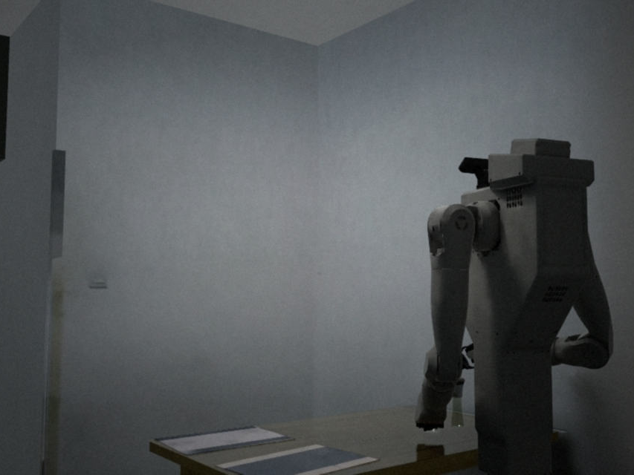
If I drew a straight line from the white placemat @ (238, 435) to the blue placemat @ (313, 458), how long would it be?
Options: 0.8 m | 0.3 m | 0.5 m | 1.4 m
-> 0.5 m
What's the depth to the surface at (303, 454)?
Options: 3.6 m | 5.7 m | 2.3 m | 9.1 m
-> 2.3 m
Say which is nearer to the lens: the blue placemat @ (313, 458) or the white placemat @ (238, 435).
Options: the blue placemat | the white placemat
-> the blue placemat
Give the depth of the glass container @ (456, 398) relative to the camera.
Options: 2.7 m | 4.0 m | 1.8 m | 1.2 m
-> 2.7 m
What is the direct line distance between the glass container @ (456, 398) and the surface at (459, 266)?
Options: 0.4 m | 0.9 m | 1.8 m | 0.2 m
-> 0.9 m
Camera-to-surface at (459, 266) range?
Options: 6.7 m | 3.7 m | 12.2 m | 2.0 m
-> 2.0 m
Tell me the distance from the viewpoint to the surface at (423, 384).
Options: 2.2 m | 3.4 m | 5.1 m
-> 2.2 m
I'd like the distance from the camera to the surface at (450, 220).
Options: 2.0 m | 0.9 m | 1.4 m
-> 2.0 m
